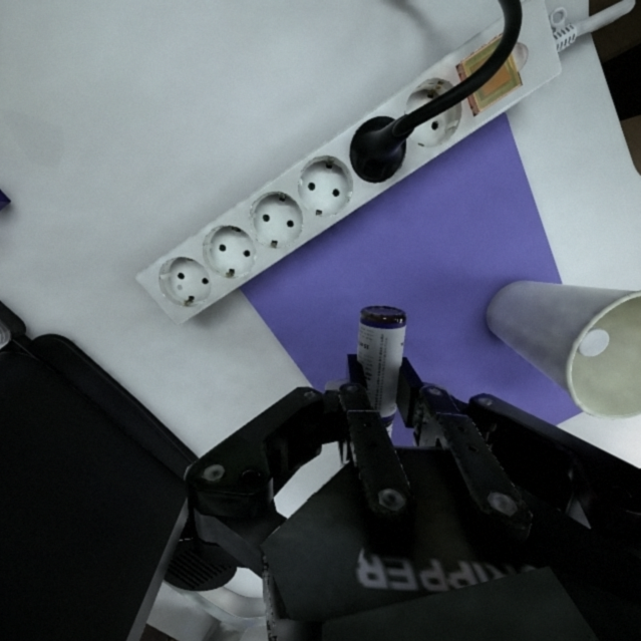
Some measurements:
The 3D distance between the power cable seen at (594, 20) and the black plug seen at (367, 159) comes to 18.5 centimetres.
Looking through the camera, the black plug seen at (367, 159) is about 19.0 centimetres away.
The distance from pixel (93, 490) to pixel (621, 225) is 51.1 centimetres.
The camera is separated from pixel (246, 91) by 21.4 centimetres.
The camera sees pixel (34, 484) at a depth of 20.6 centimetres.
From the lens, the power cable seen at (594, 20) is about 19.8 centimetres away.
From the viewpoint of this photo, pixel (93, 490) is 23.5 centimetres away.
